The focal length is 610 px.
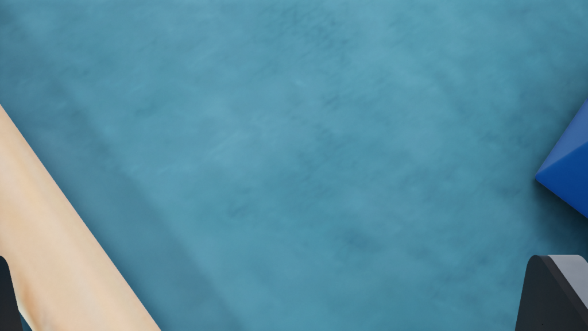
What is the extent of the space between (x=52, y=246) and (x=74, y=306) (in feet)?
0.054

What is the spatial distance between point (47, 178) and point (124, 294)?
40 millimetres

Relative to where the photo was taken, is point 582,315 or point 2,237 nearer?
point 582,315

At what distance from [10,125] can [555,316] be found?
0.150 meters

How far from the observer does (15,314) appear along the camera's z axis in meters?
0.102

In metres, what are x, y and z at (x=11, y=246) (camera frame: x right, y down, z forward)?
(-0.072, 0.021, 0.154)

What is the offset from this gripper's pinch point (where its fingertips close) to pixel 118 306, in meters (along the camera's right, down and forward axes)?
(-0.041, 0.016, 0.048)

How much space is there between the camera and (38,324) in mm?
152

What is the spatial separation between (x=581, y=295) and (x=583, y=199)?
4.85 inches

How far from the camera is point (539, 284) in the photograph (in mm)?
94

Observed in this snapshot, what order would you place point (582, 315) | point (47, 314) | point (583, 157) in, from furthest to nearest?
point (583, 157) > point (47, 314) > point (582, 315)

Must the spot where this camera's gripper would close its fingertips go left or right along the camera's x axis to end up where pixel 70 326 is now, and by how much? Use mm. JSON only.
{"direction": "left", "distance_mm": 51}

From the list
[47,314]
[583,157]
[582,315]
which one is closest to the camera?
[582,315]

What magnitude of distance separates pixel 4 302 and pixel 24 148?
82mm

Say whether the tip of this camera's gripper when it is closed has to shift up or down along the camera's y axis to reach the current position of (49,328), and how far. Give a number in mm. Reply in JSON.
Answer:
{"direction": "down", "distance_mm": 20}

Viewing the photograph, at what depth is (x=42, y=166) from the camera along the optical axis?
0.562 feet

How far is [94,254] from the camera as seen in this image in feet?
0.528

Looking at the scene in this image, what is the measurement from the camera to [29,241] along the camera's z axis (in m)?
0.154

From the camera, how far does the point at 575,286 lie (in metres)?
0.087

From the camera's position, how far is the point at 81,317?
0.492 feet

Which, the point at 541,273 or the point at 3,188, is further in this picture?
the point at 3,188

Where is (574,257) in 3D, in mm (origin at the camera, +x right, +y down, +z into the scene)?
(43, 14, 94)

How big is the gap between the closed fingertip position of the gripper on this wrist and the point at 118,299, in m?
0.065

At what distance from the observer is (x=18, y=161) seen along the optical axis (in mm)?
165

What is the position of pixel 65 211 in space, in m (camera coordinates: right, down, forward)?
(-0.062, 0.013, 0.164)

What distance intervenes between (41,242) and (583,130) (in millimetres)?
162

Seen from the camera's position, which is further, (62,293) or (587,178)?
(587,178)
